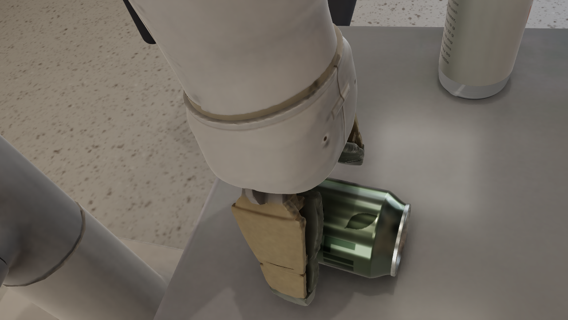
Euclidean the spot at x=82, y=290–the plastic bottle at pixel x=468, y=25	65.7cm
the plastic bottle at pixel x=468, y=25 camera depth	35.2cm
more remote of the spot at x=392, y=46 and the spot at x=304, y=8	The spot at x=392, y=46
